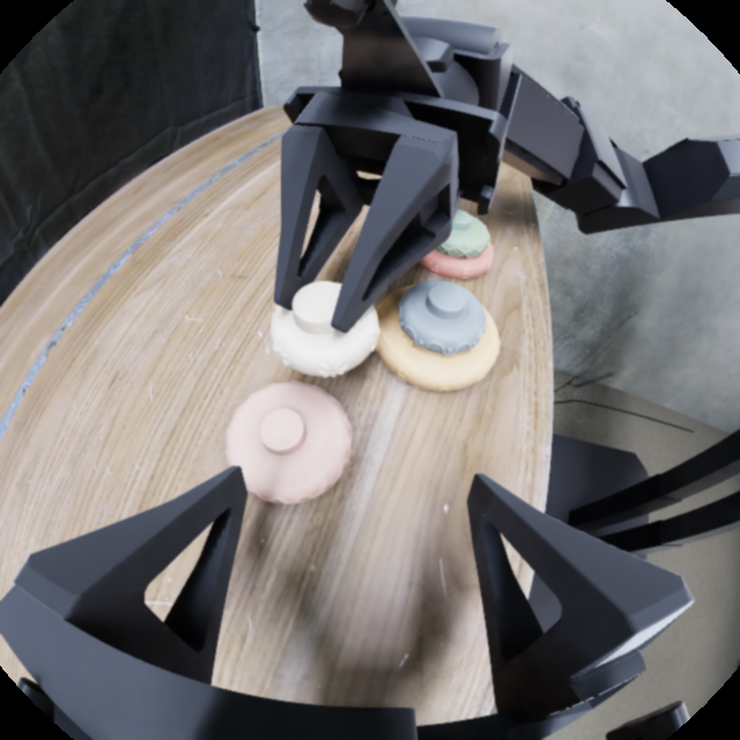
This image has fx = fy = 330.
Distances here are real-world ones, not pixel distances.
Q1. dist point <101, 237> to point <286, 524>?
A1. approx. 480 mm

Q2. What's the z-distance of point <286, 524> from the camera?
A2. approx. 165 mm

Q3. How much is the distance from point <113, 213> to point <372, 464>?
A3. approx. 562 mm

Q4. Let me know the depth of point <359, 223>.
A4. approx. 323 mm

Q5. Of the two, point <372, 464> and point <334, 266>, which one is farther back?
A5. point <334, 266>

